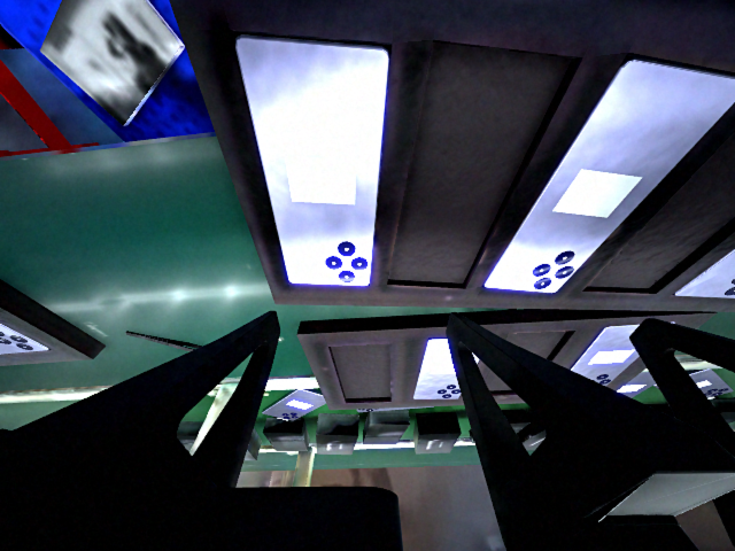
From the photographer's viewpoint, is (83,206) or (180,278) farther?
(180,278)

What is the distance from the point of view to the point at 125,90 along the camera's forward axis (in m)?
0.339

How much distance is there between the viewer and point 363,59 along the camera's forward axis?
0.366ft

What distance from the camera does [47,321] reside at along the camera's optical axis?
26.1 centimetres

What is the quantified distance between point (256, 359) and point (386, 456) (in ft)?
2.923

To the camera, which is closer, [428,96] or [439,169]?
[428,96]

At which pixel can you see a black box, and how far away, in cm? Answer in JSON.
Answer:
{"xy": [441, 436], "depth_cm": 49.1}

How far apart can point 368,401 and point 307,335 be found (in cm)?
19.3

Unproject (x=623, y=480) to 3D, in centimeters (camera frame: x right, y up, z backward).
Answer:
(4.6, -3.7, -4.1)

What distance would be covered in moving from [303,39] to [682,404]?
236 millimetres

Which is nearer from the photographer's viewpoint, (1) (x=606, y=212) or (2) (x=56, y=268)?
(1) (x=606, y=212)

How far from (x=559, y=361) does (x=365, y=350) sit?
0.846 ft

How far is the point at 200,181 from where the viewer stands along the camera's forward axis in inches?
6.72

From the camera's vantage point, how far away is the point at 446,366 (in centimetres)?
30.8

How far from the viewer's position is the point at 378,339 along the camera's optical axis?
0.890ft

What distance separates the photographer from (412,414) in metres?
0.518

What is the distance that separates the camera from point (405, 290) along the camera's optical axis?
0.718ft

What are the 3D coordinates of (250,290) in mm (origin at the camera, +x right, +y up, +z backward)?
(-126, -17, -247)
